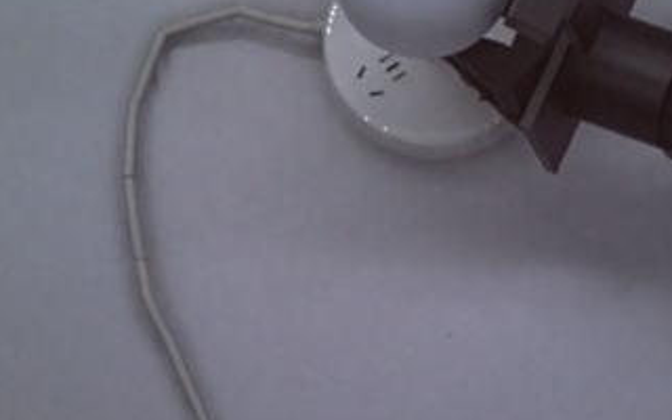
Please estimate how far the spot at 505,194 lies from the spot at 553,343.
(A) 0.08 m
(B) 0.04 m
A
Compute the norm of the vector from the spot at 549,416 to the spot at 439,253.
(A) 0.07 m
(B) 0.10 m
B
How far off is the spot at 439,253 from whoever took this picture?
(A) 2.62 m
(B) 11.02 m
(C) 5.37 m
A
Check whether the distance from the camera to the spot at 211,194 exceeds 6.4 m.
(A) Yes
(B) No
B
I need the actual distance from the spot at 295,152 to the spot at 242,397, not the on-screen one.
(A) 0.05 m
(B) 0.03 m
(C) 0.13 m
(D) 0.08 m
C
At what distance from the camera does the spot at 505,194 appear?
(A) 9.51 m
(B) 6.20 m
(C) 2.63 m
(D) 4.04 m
C
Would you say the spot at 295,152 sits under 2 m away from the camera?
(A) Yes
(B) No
B
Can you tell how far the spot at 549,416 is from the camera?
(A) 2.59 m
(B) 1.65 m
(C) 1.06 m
A
